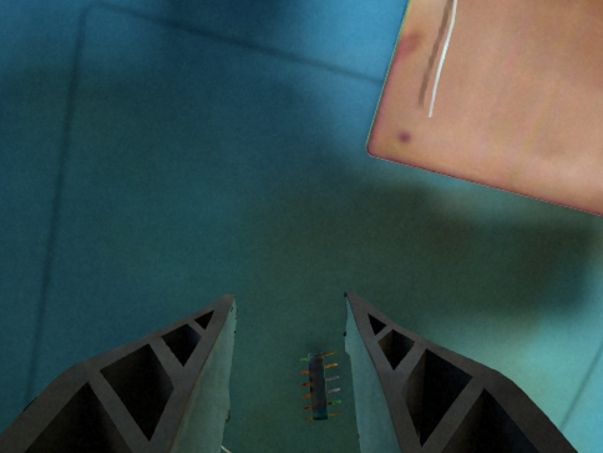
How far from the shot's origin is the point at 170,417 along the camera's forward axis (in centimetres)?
7.5

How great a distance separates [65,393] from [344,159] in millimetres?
75

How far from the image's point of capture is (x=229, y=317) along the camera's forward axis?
0.363ft

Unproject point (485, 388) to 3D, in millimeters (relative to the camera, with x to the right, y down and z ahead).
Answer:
(21, 19, 81)

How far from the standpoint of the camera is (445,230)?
143 millimetres

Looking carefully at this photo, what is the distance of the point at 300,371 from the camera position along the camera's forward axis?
0.155 meters

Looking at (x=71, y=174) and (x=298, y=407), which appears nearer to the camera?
(x=71, y=174)

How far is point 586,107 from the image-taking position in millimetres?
131

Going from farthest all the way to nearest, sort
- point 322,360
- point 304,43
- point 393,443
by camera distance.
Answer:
point 322,360
point 304,43
point 393,443

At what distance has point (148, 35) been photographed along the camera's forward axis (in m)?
0.129

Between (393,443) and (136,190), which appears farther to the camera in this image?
(136,190)

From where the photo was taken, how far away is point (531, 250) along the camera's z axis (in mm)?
145

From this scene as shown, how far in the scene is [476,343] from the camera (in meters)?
0.153

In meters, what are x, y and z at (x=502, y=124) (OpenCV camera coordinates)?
(0.038, -0.019, 0.132)

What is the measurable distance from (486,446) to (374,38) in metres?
0.077

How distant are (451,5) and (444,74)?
0.012 m

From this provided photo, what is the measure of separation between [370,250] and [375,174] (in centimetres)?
1.6
